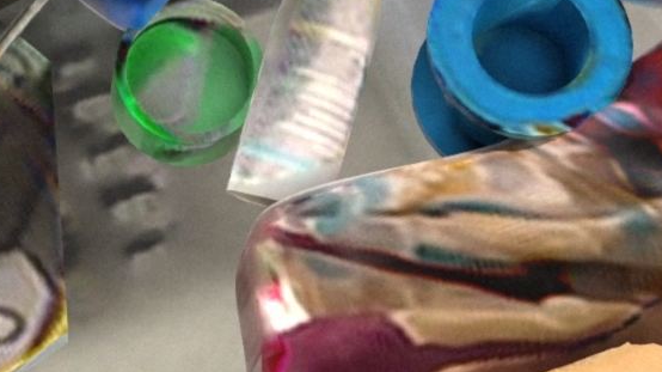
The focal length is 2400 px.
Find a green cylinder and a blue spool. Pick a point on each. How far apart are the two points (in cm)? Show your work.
Green cylinder: pixel (195, 74), depth ≈ 48.2 cm
Blue spool: pixel (501, 66), depth ≈ 48.5 cm
Gap in the image plane ≈ 6.2 cm
Depth gap = 48.5 - 48.2 = 0.3 cm
Straight-line distance = √(gap in the image plane² + depth gap²) = √(6.2² + 0.3²) = 6.2 cm
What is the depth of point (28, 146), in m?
0.47
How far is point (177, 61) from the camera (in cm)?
48.3
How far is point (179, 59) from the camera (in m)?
0.48
